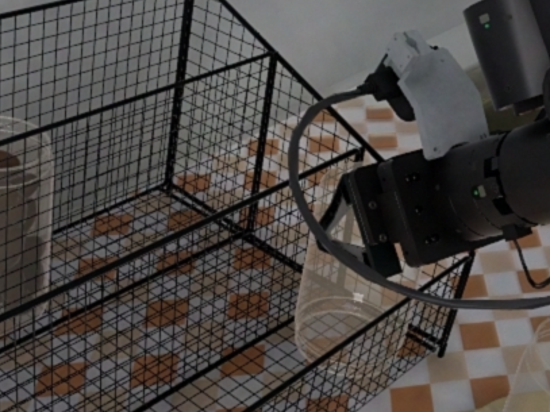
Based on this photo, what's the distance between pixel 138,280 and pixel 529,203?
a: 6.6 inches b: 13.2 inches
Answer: b
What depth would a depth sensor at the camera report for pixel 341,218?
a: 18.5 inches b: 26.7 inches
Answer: b
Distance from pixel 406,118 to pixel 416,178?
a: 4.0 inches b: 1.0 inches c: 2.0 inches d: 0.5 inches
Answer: c
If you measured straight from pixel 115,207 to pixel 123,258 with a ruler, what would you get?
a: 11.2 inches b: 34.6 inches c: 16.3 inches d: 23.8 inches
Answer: a
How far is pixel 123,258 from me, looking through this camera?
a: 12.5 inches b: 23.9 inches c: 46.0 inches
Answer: b
